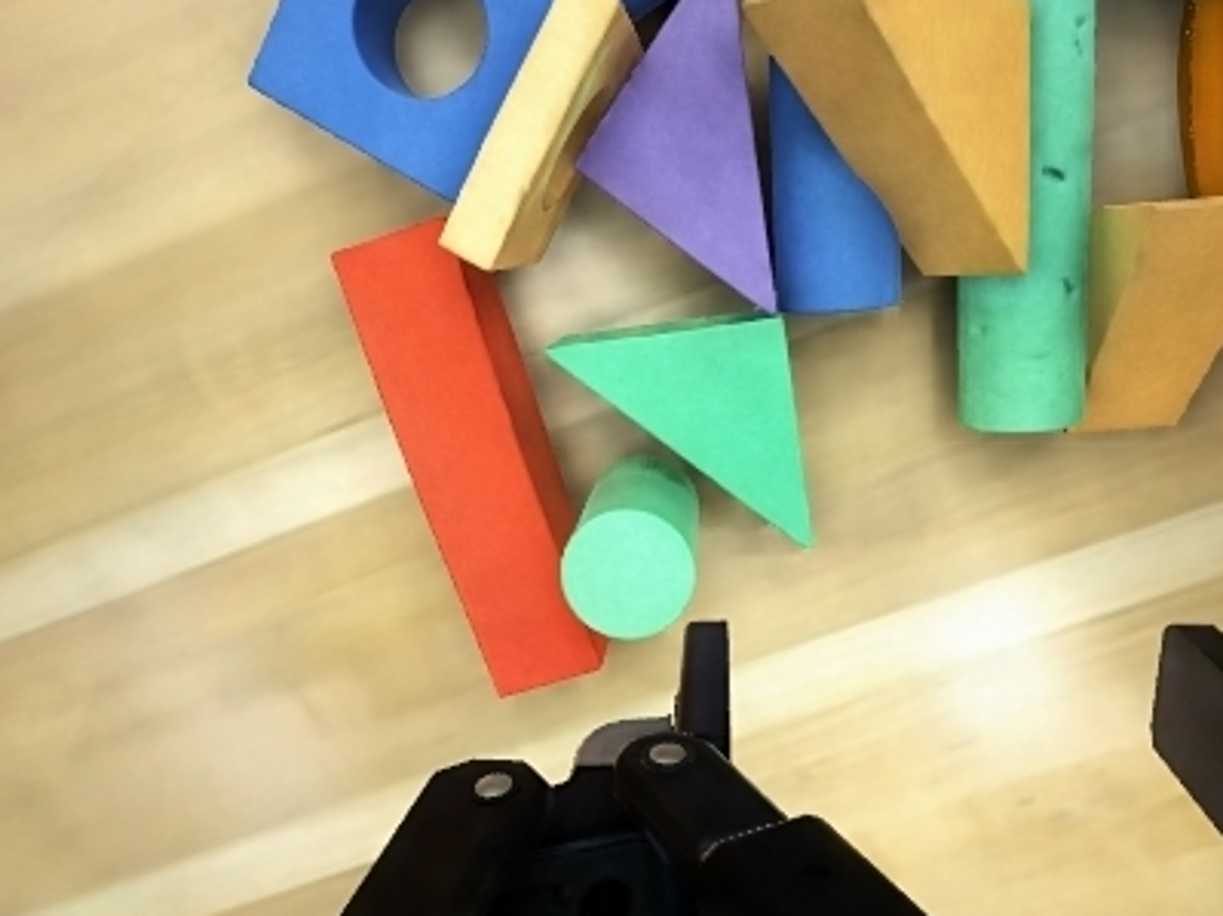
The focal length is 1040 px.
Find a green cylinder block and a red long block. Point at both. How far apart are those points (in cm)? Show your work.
Green cylinder block: at (648, 507), depth ~ 29.4 cm
Red long block: at (479, 372), depth ~ 31.4 cm
Gap in the image plane ~ 6.6 cm
Depth gap = 31.4 - 29.4 = 2.0 cm
Total distance = sqrt(gap in the image plane**2 + depth gap**2) = sqrt(6.6**2 + 2.0**2) = 6.9 cm
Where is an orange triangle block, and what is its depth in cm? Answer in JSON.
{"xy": [887, 71], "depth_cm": 25.6}
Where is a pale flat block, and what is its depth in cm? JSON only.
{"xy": [556, 105], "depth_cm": 25.9}
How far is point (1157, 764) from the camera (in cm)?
38.4
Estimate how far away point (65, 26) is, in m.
0.329
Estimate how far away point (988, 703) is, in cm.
37.9
